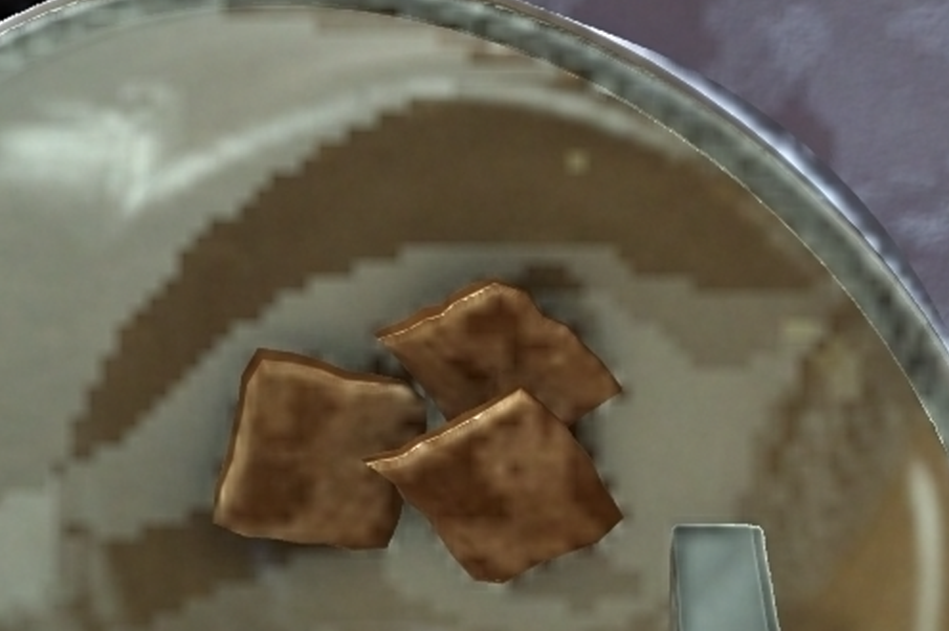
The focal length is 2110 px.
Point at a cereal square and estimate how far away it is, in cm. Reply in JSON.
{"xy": [322, 500], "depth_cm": 22.2}
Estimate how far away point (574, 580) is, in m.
0.223
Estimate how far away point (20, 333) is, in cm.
19.9
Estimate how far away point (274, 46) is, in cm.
17.7
